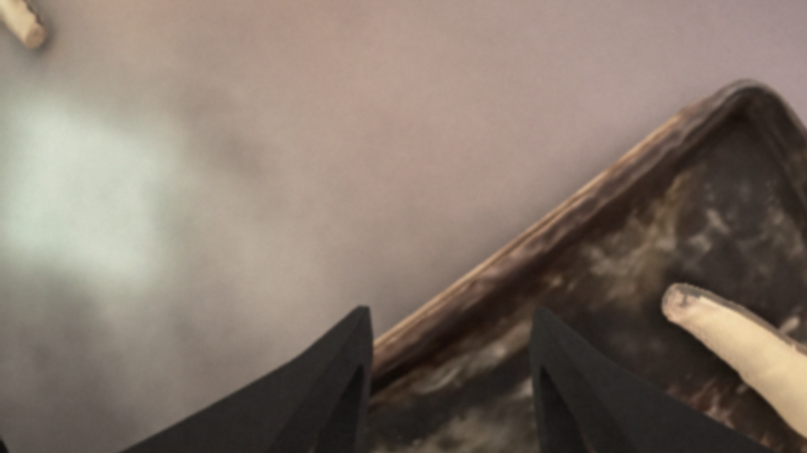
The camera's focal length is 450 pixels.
need to line the fingers up with the surface at x=757, y=405, which way, left or right? Answer: right
lateral/vertical alignment correction for the surface at x=741, y=134 Answer: 157 mm to the right, then 17 mm up
How much more must the gripper move forward for its fingers to be level with the surface at x=757, y=405? Answer: 31 mm
vertical offset, wrist-cam image, gripper line to the surface at x=757, y=405 Answer: 107 mm down
